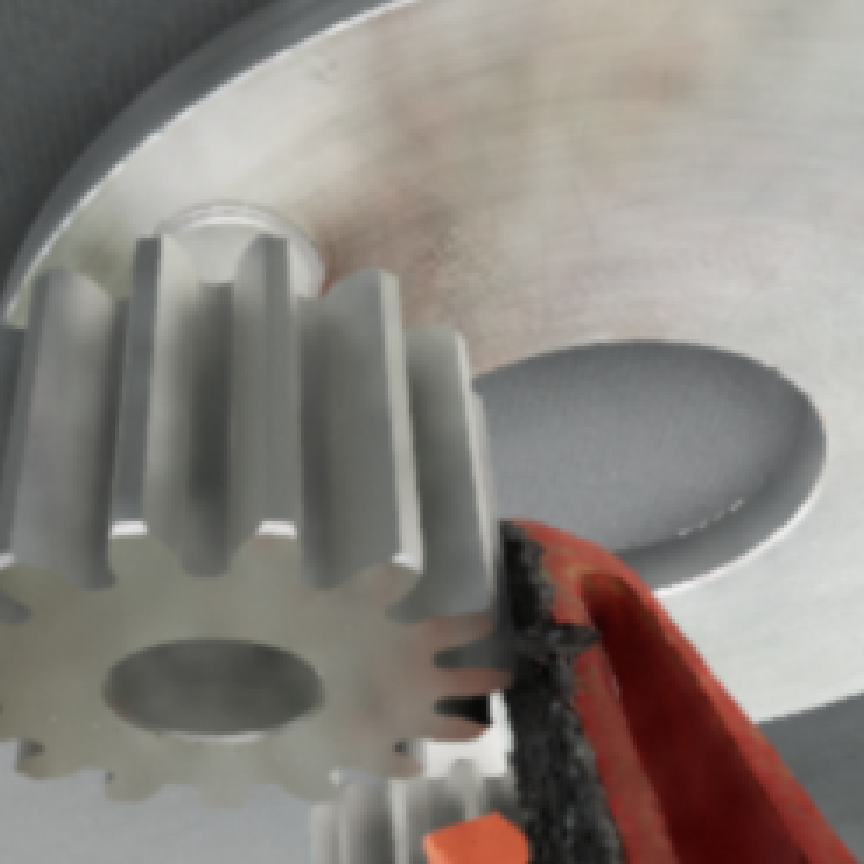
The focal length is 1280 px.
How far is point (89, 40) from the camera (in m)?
0.11
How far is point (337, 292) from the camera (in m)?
0.09
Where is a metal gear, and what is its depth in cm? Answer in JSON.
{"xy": [316, 501], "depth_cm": 8.3}
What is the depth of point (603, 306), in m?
0.12
